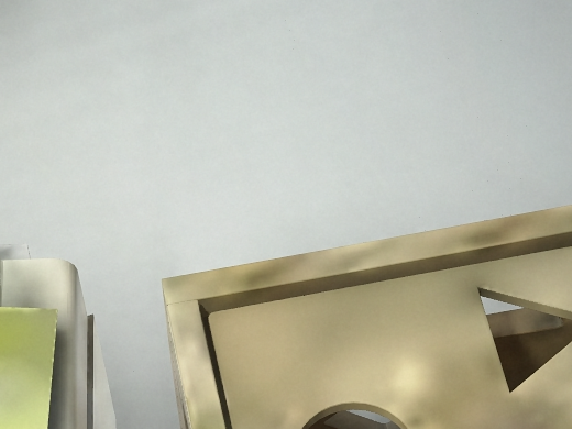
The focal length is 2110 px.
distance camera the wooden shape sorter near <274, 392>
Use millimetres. 585 millimeters.
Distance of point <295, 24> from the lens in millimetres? 822 millimeters.
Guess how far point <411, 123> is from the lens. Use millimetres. 797 millimeters.
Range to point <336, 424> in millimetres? 685 millimeters.
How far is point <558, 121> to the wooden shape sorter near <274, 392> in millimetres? 252 millimeters.
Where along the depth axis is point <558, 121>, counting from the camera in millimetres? 797 millimeters.
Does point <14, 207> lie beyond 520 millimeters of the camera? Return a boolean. True
